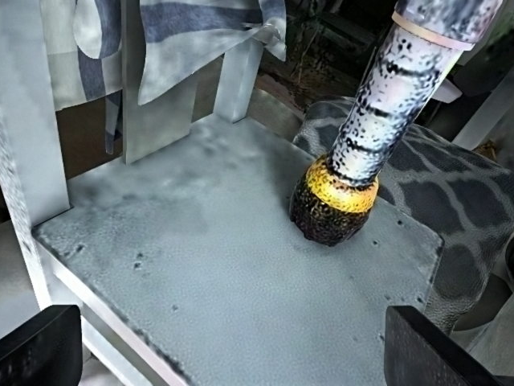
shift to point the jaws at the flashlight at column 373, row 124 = 86 millimetres right; 73 millimetres up
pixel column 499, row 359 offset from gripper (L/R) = 241 millimetres right
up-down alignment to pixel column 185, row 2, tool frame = 145 millimetres up
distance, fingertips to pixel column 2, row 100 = 166 millimetres
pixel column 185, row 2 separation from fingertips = 192 millimetres
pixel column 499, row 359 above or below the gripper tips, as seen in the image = below
